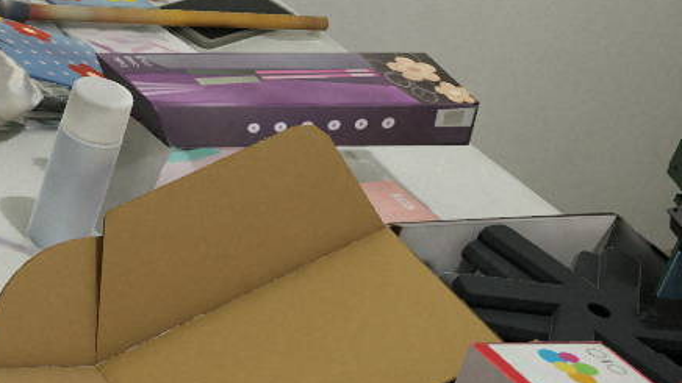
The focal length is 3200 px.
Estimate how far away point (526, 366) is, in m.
2.277
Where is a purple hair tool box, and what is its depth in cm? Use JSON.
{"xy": [265, 100], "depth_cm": 276.2}
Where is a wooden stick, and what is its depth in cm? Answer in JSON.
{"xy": [122, 16], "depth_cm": 314.6}
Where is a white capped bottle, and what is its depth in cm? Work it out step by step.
Pixel: (68, 188)
Opposite edges: (50, 156), (110, 175)
Apparent size = sqrt((110 - 50)^2 + (175 - 156)^2) = 63 px
Real size ≈ 5.4 cm
Depth = focal length * real size / apparent size = 3200 * 5.4 / 63 = 274.3 cm
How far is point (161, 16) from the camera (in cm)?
316.9
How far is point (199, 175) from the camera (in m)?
2.531
